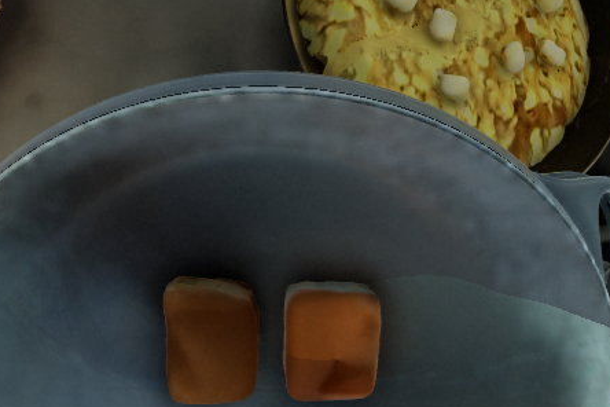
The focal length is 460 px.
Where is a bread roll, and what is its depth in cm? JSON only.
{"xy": [320, 315], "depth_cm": 28.4}
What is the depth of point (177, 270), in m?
0.321
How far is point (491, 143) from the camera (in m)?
0.132
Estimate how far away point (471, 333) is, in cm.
25.7
